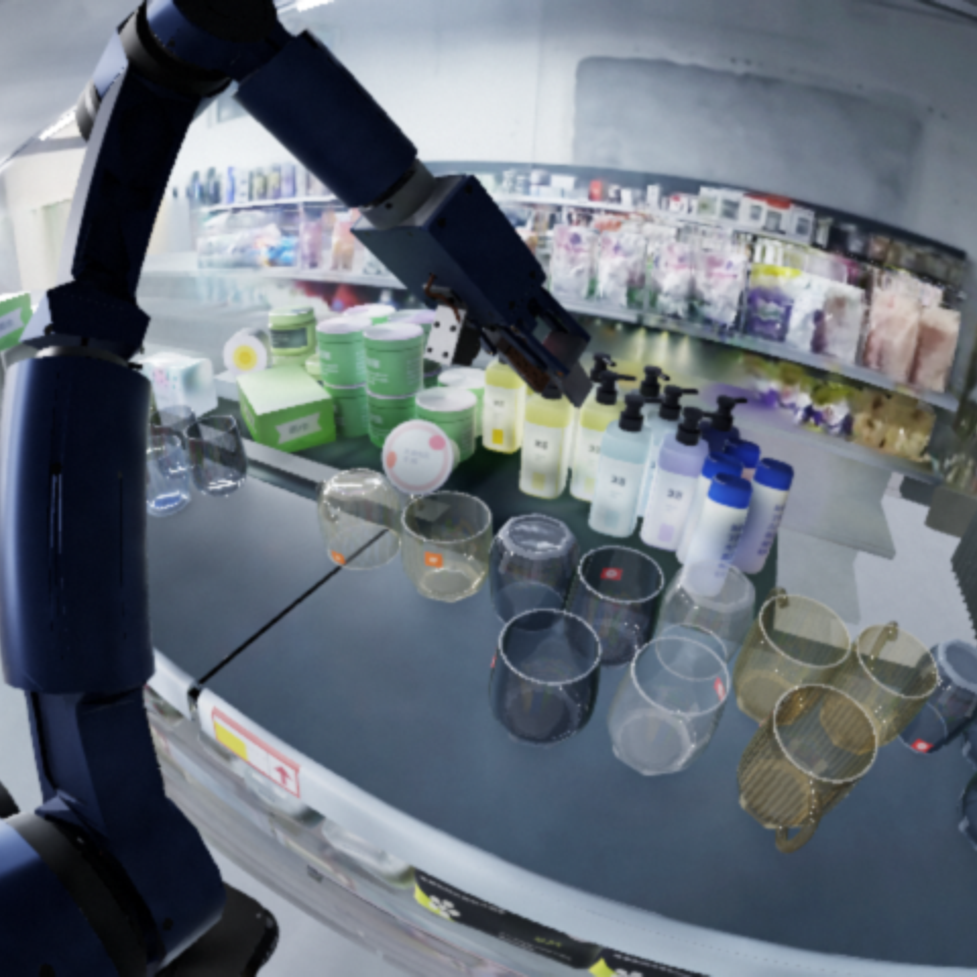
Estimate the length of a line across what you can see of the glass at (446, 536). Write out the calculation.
Actual size: about 11.3 cm
Edges: (446, 492), (446, 601)
Size in pixels = 601 - 492 = 109 px
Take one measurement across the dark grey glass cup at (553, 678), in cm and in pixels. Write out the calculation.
Actual size: about 7.7 cm
Edges: (492, 669), (598, 686)
Size in pixels = sqrt((598 - 492)^2 + (686 - 669)^2) = 107 px
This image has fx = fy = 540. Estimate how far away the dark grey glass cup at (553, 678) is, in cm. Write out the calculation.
Distance = focal length * actual size / size in pixels = 540 * 7.7 / 107 = 38.9 cm
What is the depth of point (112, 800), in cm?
12.5
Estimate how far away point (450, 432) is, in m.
0.808
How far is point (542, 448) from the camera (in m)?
0.728
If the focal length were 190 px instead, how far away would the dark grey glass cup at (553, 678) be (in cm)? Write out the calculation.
Distance = focal length * actual size / size in pixels = 190 * 7.7 / 107 = 13.7 cm
